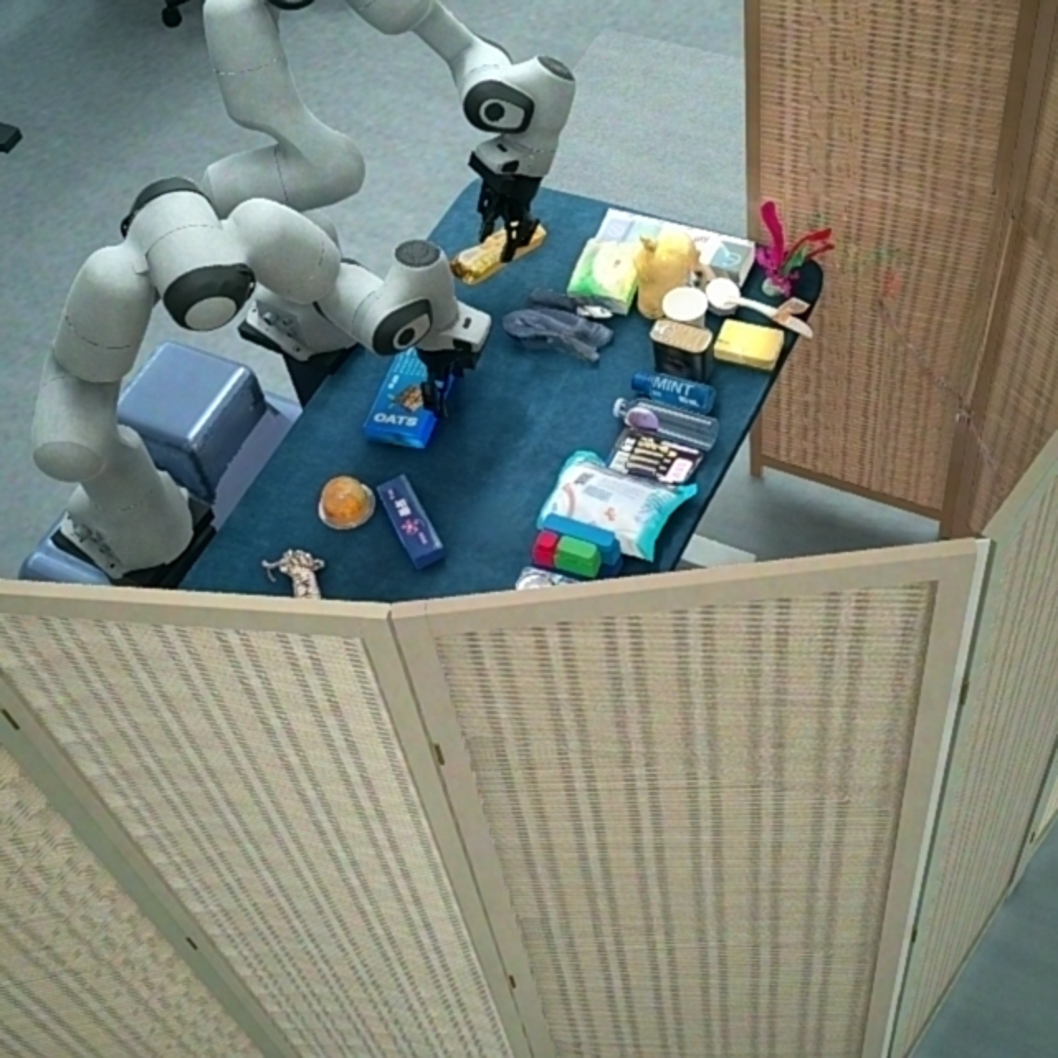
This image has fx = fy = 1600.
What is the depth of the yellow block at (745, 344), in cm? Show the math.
Real size ≈ 10.5 cm
Edges: (717, 339), (780, 352)
Apparent size = √((780 − 717)² + (352 − 339)²) = 64 px
Distance = focal length × real size / apparent size = 1600 × 10.5 / 64 = 262.5 cm
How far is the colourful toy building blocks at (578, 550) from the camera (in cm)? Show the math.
Real size ≈ 14.0 cm
Edges: (537, 538), (623, 563)
Apparent size = √((623 − 537)² + (563 − 538)²) = 90 px
Distance = focal length × real size / apparent size = 1600 × 14.0 / 90 = 248.9 cm
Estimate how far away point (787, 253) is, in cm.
276.7
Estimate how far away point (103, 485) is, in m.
2.354
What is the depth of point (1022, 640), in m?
1.632
